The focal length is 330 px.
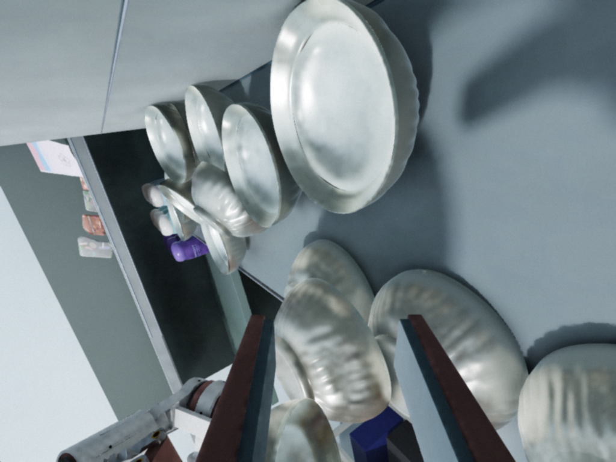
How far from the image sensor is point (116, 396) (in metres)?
1.401

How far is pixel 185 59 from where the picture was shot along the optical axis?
0.258 m

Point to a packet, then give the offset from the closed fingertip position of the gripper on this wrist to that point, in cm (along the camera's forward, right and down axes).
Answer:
[96,247], offset (92.1, -67.0, 1.6)

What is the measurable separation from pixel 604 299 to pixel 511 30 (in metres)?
0.126

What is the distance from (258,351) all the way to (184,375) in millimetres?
1694

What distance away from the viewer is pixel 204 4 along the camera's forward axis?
16.2cm

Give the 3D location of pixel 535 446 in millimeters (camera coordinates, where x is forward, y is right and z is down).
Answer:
(155, 107, 102)

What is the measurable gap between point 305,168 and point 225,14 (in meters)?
0.103

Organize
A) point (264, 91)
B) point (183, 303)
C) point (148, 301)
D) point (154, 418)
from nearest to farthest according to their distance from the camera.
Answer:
point (264, 91)
point (154, 418)
point (148, 301)
point (183, 303)

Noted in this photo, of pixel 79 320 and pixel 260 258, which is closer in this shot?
pixel 260 258

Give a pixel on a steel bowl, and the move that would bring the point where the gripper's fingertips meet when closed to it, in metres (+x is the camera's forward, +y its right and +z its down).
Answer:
[328, 357], offset (0.110, 0.004, 0.047)

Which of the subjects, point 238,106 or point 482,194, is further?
point 238,106

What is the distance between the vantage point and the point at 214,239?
0.583 metres

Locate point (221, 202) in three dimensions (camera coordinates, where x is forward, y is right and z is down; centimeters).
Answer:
(36.9, -9.7, -3.2)

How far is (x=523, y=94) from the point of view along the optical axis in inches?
5.78

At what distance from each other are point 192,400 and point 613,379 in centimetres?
50.2

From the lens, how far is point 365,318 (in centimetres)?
29.3

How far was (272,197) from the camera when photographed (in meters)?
0.340

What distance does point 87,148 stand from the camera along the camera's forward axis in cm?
86.4
